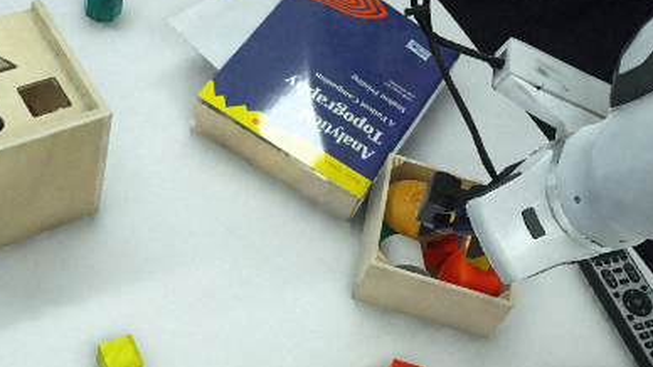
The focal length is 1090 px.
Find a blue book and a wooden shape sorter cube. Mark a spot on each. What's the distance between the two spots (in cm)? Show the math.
Blue book: pixel (329, 113), depth ~ 105.9 cm
Wooden shape sorter cube: pixel (27, 95), depth ~ 102.4 cm
Offset across the image ~ 28.6 cm
Depth offset = 105.9 - 102.4 = 3.5 cm
Straight-line distance = sqrt(offset across the image**2 + depth offset**2) = sqrt(28.6**2 + 3.5**2) = 28.8 cm
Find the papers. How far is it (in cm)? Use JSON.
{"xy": [236, 9], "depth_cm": 110.5}
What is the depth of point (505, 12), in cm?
242.5
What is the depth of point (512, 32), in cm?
239.1
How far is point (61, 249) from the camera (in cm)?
96.6
